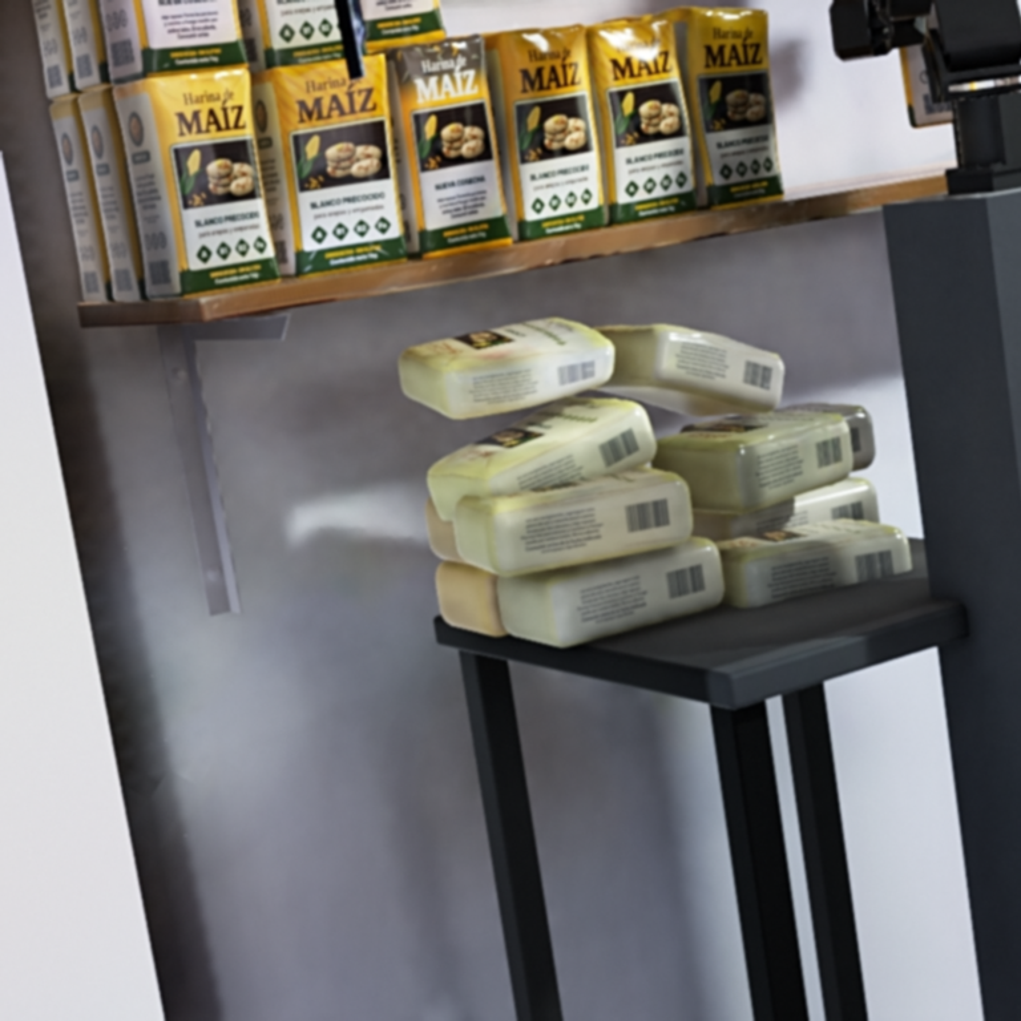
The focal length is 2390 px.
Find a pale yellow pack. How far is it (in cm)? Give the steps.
Pixel: (515, 456)
Endpoints: (428, 482), (648, 418)
Size in the image = √((648 - 428)² + (482 - 418)²) = 229 px
True size ≈ 20.4 cm
Depth = focal length × true size / size in the image = 2390 × 20.4 / 229 = 212.9 cm
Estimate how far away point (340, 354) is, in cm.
235.8
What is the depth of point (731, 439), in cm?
214.6
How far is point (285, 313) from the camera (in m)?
2.057
